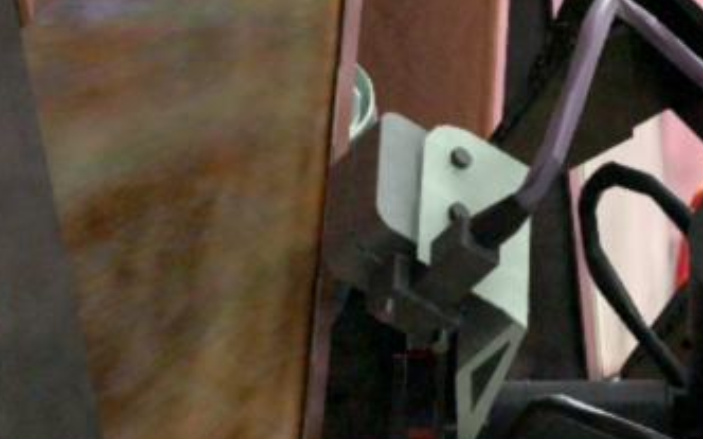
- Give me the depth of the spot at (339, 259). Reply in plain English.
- Close to 119.6 centimetres.
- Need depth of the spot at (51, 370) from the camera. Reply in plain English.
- 86.6 centimetres, roughly.
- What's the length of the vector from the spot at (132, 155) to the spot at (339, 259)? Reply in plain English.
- I get 9.3 centimetres.
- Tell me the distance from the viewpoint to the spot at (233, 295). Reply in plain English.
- About 122.7 centimetres from the camera.
